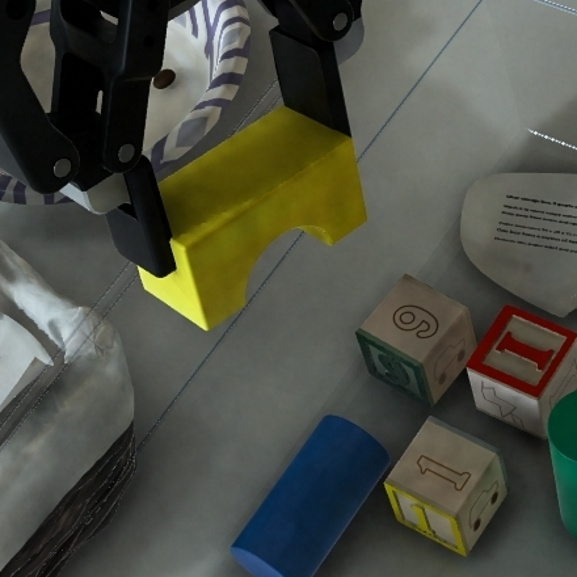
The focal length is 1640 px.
Looking from the camera, how much further away is the wooden letter block at pixel (443, 460) than the yellow block at pixel (223, 235)? In centimeters, please. -> 13.1 cm
Is the toy block at pixel (533, 346) less than 100 cm away from where the picture was taken? Write 1 for yes and 0 for no. -> 1
What's the camera depth reading for the blue block at pixel (290, 548)? In centimeters, please. -> 56.2 cm
